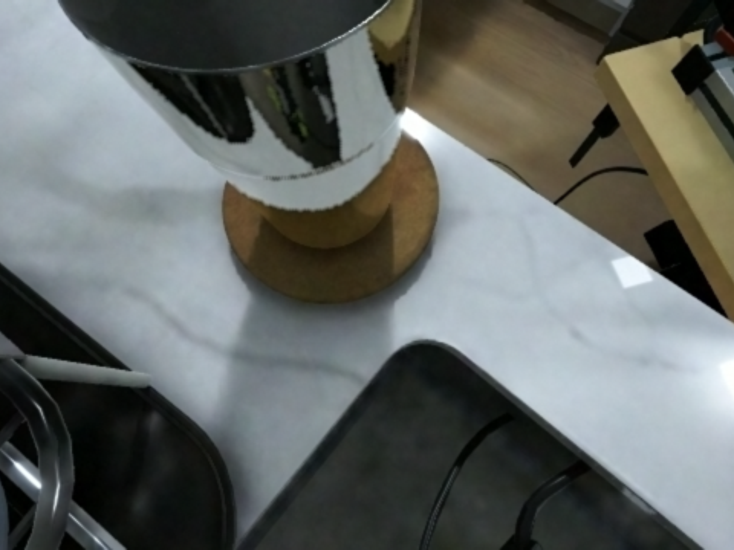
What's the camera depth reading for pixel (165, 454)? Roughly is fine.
13cm
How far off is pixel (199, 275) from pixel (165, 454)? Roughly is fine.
7cm
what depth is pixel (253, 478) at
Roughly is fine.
14cm
